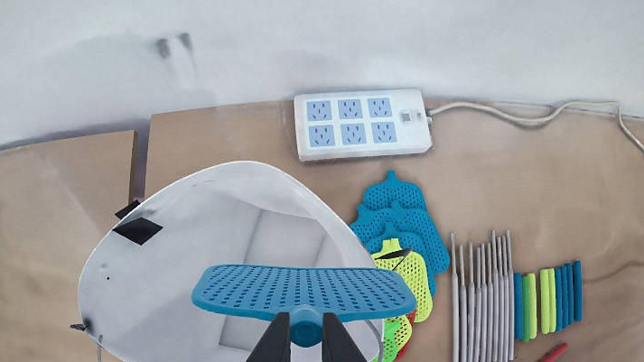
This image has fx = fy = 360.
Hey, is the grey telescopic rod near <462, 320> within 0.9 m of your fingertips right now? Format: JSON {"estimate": true}
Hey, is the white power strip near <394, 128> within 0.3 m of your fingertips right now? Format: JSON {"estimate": false}
